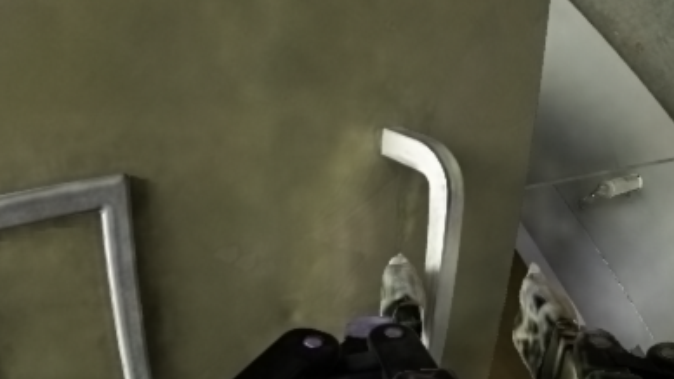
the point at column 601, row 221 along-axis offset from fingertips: 37.9 cm
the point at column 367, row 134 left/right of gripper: left
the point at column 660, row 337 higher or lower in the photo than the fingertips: lower
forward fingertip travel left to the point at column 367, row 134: 1.2 cm
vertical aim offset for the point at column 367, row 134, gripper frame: up by 5.1 cm
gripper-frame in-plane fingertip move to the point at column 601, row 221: right by 22.0 cm, then down by 8.8 cm
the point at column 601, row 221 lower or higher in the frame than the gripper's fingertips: higher
